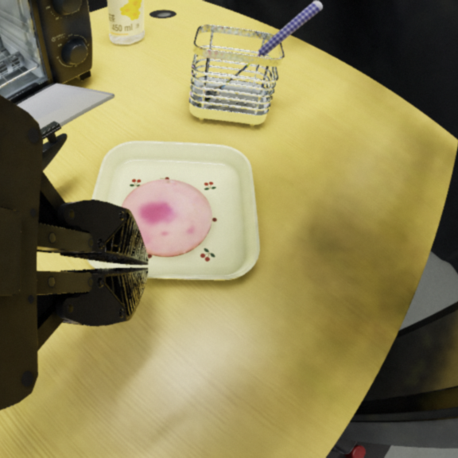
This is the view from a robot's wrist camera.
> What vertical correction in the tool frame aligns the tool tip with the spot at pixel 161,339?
For the arm to point straight at the spot at pixel 161,339, its up/down shift in the gripper frame is 5.8 centimeters down.
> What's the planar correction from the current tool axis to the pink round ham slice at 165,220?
To center the pink round ham slice at 165,220 on the tool axis, the gripper moves 1.4 centimeters to the left and 4.4 centimeters up.
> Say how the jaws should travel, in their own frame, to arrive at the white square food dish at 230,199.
Should be 4.1 centimeters to the right, 6.9 centimeters up and 11.2 centimeters forward.
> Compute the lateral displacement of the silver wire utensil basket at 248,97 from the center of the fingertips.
Should be 5.5 centimeters to the right.
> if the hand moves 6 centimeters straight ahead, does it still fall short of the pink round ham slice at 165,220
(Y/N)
Y
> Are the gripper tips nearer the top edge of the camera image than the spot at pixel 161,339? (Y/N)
Y.
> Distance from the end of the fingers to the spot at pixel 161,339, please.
7.2 centimeters away.
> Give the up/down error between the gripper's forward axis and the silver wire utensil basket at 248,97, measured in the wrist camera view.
Go 22.8 centimeters up.
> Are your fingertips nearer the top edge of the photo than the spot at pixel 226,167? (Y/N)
N.
